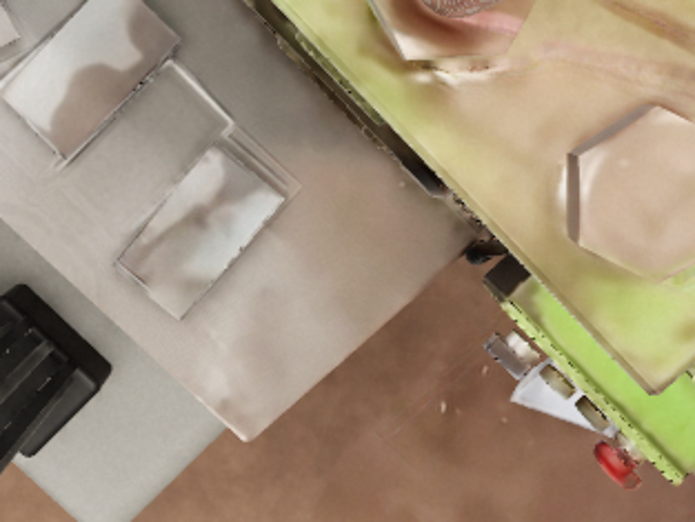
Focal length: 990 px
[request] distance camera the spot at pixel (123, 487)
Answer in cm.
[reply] around 126.1 cm
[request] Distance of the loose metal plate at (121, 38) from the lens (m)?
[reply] around 0.665 m
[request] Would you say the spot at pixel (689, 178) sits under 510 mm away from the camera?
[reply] yes
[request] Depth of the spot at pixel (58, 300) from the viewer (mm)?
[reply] around 1214 mm
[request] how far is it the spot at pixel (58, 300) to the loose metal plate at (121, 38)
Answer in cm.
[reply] around 61.8 cm
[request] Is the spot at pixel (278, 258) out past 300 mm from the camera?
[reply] yes
